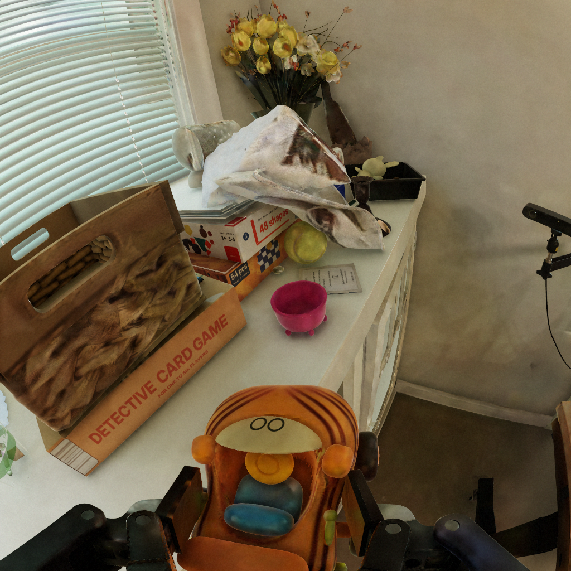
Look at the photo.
**Question:** Please tell me if, in the camera image, the end effector must shift up or down to be aimed at the pink cup at [297, 300].
**Answer:** up

**Question:** Please tell me if, in the camera image, the end effector must shift up or down to be aimed at the wicker basket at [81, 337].
**Answer:** up

**Question:** Please tell me if, in the camera image, the end effector must shift up or down to be aimed at the crumpled cloth bag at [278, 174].
**Answer:** up

